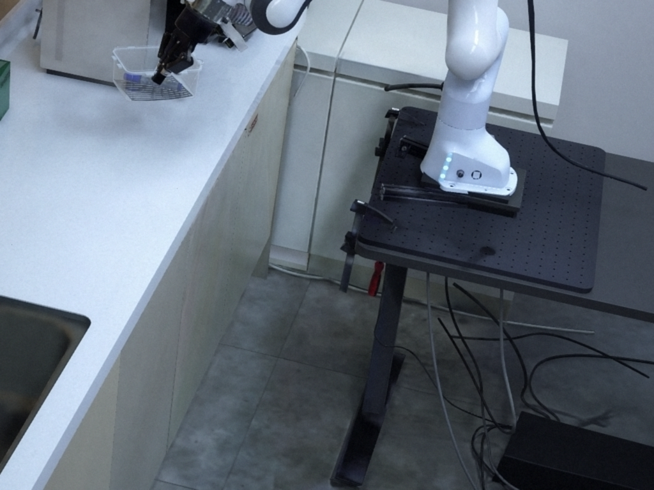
[request] Give me the depth of point column 235, row 410. In feet, please. Just the number.
[reply] 13.2
[request] Give me the depth of point column 527, row 325. In feet, please. Just the number.
[reply] 14.9
[request] Give me the depth of point column 395, row 171. In feet, please. Just the number.
[reply] 12.1
[request] Give me the depth of point column 207, row 41. In feet, please. Just the number.
[reply] 12.6
[request] Give me the depth of point column 294, row 410. In feet, please. Just the number.
[reply] 13.3
